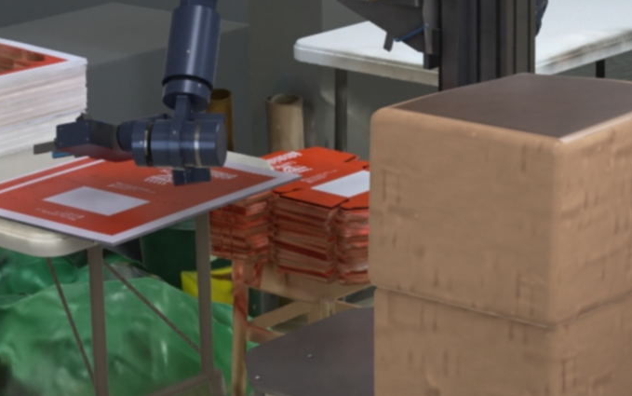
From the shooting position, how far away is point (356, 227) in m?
4.270

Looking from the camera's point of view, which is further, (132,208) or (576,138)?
(132,208)

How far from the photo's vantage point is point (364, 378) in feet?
12.887

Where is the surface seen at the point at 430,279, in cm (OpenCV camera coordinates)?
(16.2, 11.6, 315.8)

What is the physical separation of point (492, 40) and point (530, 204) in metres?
0.713

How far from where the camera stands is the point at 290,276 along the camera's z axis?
14.458ft

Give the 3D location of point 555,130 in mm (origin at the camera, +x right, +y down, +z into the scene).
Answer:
(325, -91, 3023)

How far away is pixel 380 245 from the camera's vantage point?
320.5 centimetres

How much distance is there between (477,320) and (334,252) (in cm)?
120.1

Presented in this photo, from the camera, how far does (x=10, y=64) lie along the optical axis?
4390 millimetres

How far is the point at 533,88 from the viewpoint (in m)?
3.256

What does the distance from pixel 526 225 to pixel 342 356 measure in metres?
1.068

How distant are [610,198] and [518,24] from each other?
0.669 m

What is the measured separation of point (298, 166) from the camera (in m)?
4.563

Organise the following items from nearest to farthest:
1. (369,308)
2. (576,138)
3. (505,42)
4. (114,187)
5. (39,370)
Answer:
(576,138), (505,42), (114,187), (369,308), (39,370)

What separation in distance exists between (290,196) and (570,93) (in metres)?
1.224

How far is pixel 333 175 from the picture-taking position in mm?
4492

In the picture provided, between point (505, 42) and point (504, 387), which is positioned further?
point (505, 42)

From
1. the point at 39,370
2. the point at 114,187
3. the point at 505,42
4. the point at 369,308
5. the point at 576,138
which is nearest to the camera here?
the point at 576,138

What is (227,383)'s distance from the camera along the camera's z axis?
15.835 feet

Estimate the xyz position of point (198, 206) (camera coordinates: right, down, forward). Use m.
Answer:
(-0.200, 0.014, 3.787)

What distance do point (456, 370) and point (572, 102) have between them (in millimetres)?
416
